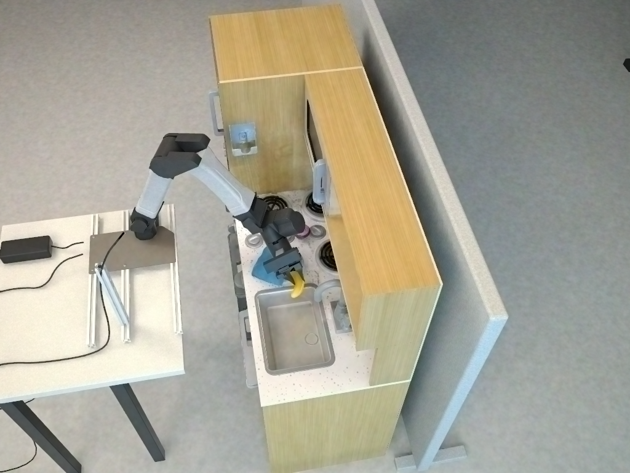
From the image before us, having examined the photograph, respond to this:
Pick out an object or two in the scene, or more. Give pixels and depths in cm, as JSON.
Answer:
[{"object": "tap spout", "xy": [342, 301], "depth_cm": 161.5}, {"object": "power supply", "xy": [23, 250], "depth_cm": 169.1}]

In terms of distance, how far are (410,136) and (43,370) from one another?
1.08 meters

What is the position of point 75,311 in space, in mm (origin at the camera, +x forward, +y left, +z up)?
(1617, 623, -196)

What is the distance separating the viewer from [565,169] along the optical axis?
2885 millimetres

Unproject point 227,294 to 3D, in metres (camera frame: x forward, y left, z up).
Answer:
(2.445, 0.345, -0.229)

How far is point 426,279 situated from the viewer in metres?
1.24

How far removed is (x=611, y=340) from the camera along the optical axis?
2349 millimetres

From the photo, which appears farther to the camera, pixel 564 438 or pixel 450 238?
pixel 564 438

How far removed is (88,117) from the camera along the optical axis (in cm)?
304.3

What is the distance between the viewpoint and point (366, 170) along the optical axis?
4.650 feet

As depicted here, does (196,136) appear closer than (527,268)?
Yes

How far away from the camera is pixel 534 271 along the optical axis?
8.319 feet

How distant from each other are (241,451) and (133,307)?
0.73 metres

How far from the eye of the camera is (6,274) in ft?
5.52

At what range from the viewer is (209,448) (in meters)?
2.08

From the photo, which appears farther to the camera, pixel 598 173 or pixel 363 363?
pixel 598 173

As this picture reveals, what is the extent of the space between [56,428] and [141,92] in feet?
5.71

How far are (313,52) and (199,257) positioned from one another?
3.772 ft
